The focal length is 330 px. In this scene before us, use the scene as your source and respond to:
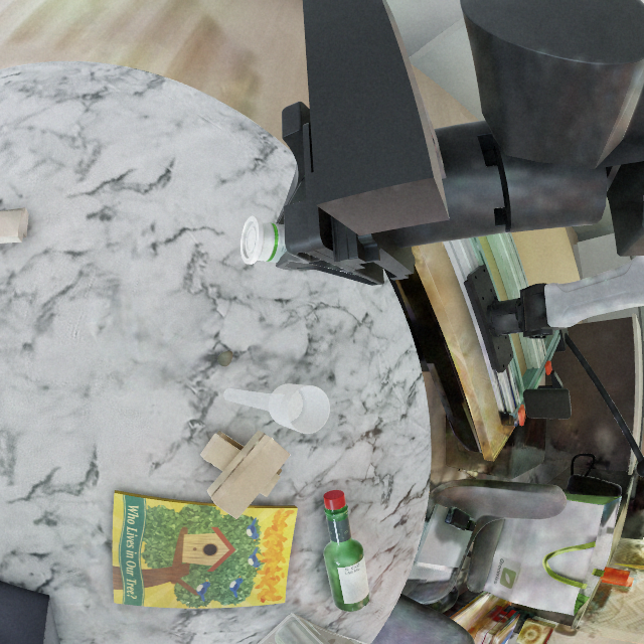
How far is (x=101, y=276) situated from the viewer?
0.823 feet

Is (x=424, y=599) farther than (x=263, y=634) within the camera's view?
Yes

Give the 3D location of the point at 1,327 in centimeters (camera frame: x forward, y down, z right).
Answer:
(19.2, 0.5, -28.5)

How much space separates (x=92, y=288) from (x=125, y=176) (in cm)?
11.9

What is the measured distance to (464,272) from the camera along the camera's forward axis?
1.868ft

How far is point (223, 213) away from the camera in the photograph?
32.3 centimetres

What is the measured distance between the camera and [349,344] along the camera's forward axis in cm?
38.9

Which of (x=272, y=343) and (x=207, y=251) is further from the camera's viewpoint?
(x=272, y=343)

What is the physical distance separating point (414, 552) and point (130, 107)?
0.721m

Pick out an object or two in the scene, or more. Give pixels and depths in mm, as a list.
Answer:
- green bottle (342, 552): 305 mm
- wooden block (256, 463): 249 mm
- tote bag (517, 573): 884 mm
- yellow book (165, 575): 229 mm
- translucent plastic scoop (283, 401): 295 mm

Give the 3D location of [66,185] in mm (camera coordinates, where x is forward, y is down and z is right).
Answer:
(233, -134, -250)

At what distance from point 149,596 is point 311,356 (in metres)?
0.320

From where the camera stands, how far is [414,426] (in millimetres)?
434

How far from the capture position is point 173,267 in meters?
0.290

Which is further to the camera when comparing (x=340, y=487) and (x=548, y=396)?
(x=548, y=396)

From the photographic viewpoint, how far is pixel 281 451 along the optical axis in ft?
0.861

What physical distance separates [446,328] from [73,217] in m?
0.575

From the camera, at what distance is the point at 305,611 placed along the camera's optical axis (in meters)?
0.307
